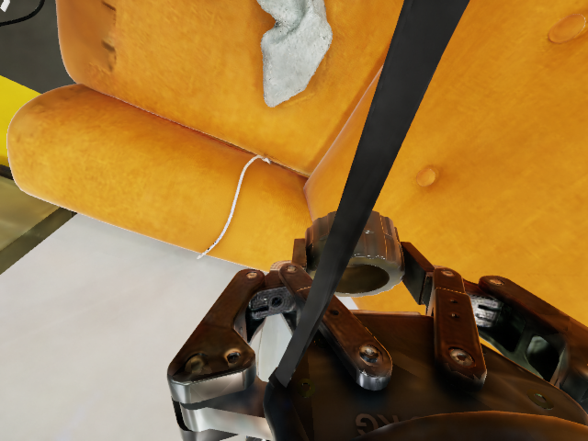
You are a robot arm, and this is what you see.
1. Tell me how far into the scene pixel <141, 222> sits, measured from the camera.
about 18.4 inches
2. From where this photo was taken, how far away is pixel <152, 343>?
about 16.9 inches
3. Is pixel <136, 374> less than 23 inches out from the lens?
yes
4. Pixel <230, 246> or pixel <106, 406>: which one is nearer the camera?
pixel <106, 406>
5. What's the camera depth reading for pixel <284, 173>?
about 22.8 inches
